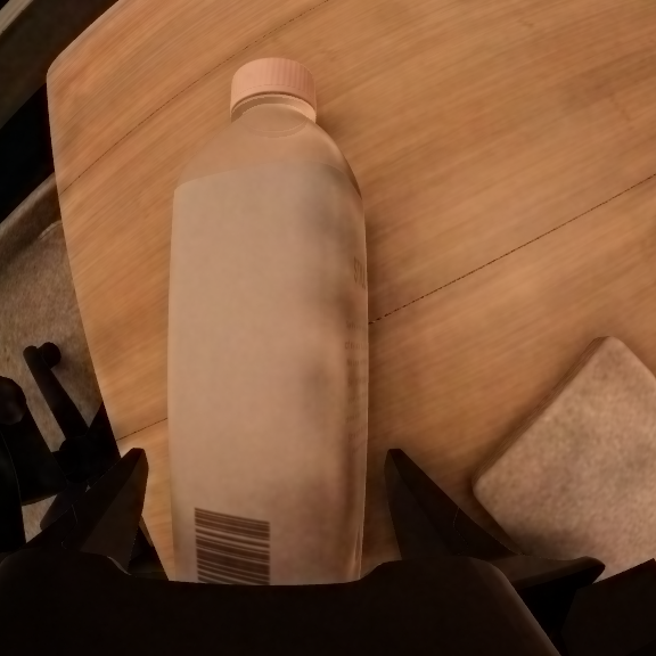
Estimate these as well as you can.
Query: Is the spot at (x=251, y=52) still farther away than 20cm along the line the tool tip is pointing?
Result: no
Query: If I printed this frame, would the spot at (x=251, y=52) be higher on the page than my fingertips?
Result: yes
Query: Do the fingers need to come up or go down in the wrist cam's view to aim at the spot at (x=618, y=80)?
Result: up
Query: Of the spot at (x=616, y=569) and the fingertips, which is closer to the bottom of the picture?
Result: the spot at (x=616, y=569)
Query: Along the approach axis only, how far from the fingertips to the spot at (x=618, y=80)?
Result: roughly 4.8cm
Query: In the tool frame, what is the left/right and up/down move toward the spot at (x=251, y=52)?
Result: left: 0.8cm / up: 14.1cm
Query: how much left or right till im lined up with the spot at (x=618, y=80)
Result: right: 14.7cm
